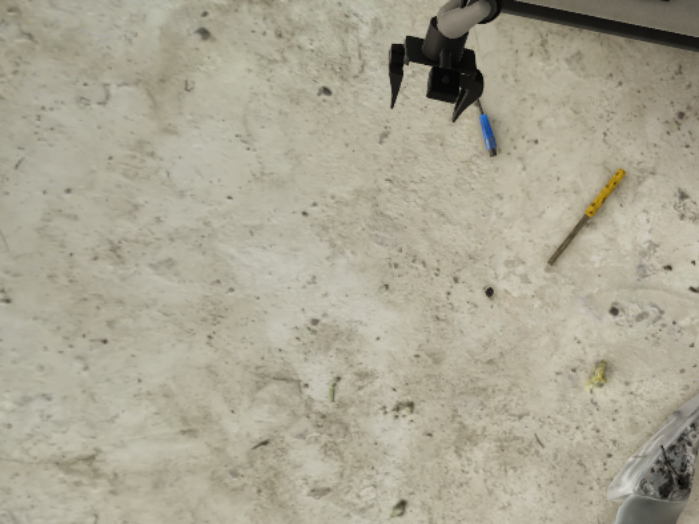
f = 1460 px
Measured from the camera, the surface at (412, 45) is 7 feet away.
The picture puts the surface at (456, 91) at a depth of 6 feet.
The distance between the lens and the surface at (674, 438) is 9 feet.
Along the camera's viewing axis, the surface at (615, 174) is 9 feet out.
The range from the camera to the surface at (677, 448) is 9 feet.
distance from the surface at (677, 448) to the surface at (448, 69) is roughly 3 feet
